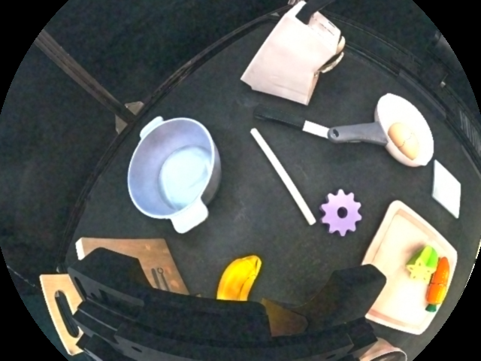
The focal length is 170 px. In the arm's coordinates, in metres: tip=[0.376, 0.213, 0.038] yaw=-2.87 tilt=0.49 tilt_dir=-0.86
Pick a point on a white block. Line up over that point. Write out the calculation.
White block: pixel (291, 55)
Where the gripper would land: (235, 294)
Error right in the image ≈ 0.056 m
Error up in the image ≈ 0.248 m
Image right, in the arm's axes = (cos(yaw), sin(yaw)) = (cos(-2.87), sin(-2.87)) = (-0.963, -0.268)
Image up, in the arm's axes = (-sin(yaw), cos(yaw)) = (0.268, -0.963)
Move = error right · image right + error up · image up = 0.056 · (-0.963, -0.268) + 0.248 · (0.268, -0.963) = (0.013, -0.254) m
Target = tip + move = (0.376, 0.213) + (0.013, -0.254) = (0.389, -0.041) m
Length of the move = √(0.013² + (-0.254)²) = 0.254 m
Lined up to begin with (within 0.02 m)? 0.254 ≥ 0.02, so no
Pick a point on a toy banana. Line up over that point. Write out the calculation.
Toy banana: pixel (232, 280)
Where the gripper would land: (235, 294)
Error right in the image ≈ -0.004 m
Error up in the image ≈ 0.016 m
Image right, in the arm's axes = (cos(yaw), sin(yaw)) = (cos(-2.87), sin(-2.87)) = (-0.963, -0.268)
Image up, in the arm's axes = (-sin(yaw), cos(yaw)) = (0.268, -0.963)
Move = error right · image right + error up · image up = -0.004 · (-0.963, -0.268) + 0.016 · (0.268, -0.963) = (0.008, -0.014) m
Target = tip + move = (0.376, 0.213) + (0.008, -0.014) = (0.384, 0.199) m
Length of the move = √(0.008² + (-0.014)²) = 0.016 m
Lined up to begin with (within 0.02 m)? 0.016 < 0.02, so yes
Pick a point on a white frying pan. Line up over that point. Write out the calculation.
White frying pan: pixel (384, 118)
Where the gripper would land: (235, 294)
Error right in the image ≈ 0.215 m
Error up in the image ≈ 0.230 m
Image right, in the arm's axes = (cos(yaw), sin(yaw)) = (cos(-2.87), sin(-2.87)) = (-0.963, -0.268)
Image up, in the arm's axes = (-sin(yaw), cos(yaw)) = (0.268, -0.963)
Move = error right · image right + error up · image up = 0.215 · (-0.963, -0.268) + 0.230 · (0.268, -0.963) = (-0.145, -0.279) m
Target = tip + move = (0.376, 0.213) + (-0.145, -0.279) = (0.231, -0.066) m
Length of the move = √((-0.145)² + (-0.279)²) = 0.314 m
Lined up to begin with (within 0.02 m)? 0.314 ≥ 0.02, so no
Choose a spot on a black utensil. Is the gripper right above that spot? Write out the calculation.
Black utensil: pixel (258, 111)
Where the gripper would land: (235, 294)
Error right in the image ≈ 0.011 m
Error up in the image ≈ 0.220 m
Image right, in the arm's axes = (cos(yaw), sin(yaw)) = (cos(-2.87), sin(-2.87)) = (-0.963, -0.268)
Image up, in the arm's axes = (-sin(yaw), cos(yaw)) = (0.268, -0.963)
Move = error right · image right + error up · image up = 0.011 · (-0.963, -0.268) + 0.220 · (0.268, -0.963) = (0.048, -0.215) m
Target = tip + move = (0.376, 0.213) + (0.048, -0.215) = (0.424, -0.002) m
Length of the move = √(0.048² + (-0.215)²) = 0.220 m
Lined up (within 0.02 m)? 0.220 ≥ 0.02, so no
